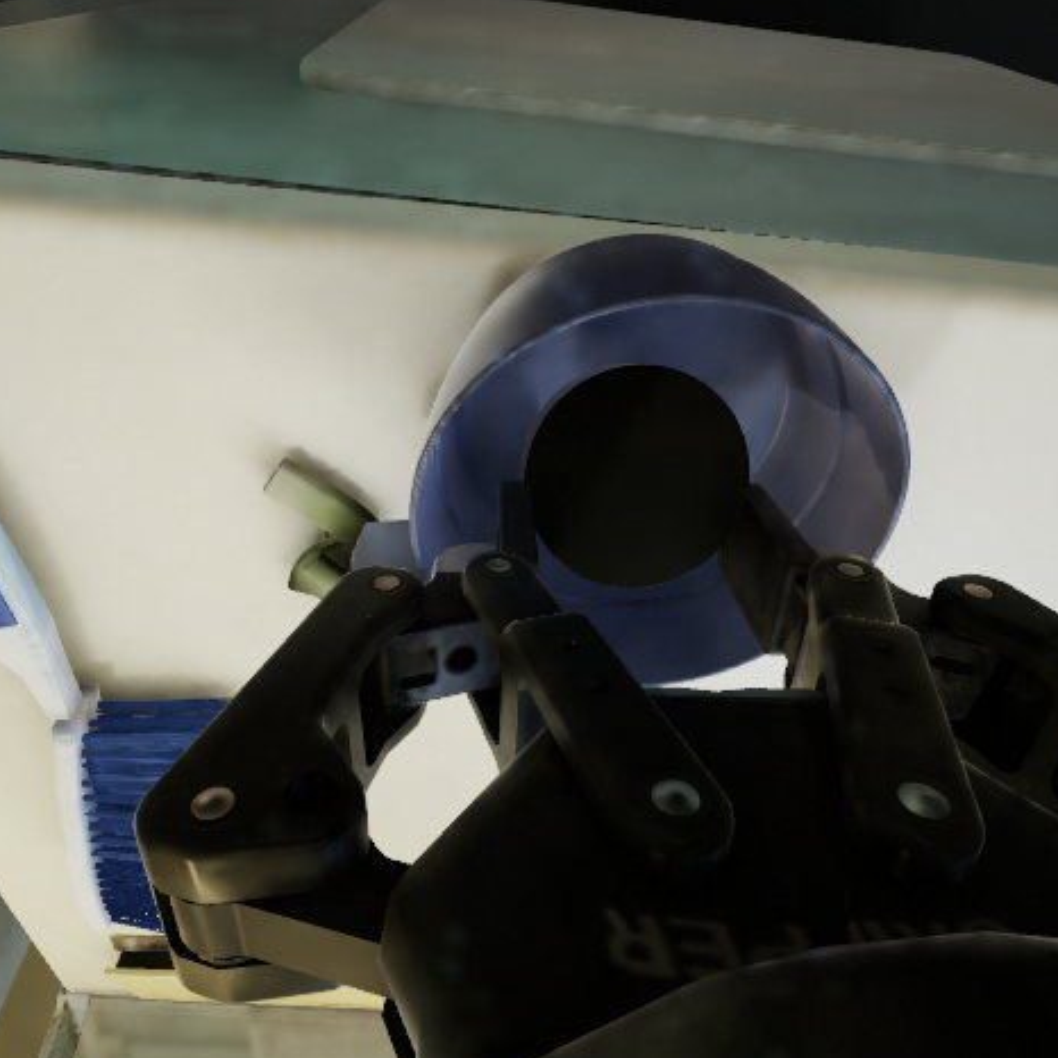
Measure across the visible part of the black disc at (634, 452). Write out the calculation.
Real size ≈ 4.9 cm
Edge pixels: (634, 363), (634, 588)
Size in pixels = 588 − 363 = 225 px
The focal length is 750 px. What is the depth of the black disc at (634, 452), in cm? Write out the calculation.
Depth = focal length × real size / size in pixels = 750 × 4.9 / 225 = 16.3 cm
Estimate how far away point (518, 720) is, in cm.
10.6
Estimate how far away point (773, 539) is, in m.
0.143
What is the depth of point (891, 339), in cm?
18.9
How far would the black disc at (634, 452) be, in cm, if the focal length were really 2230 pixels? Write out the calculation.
Depth = focal length × real size / size in pixels = 2230 × 4.9 / 225 = 48.6 cm
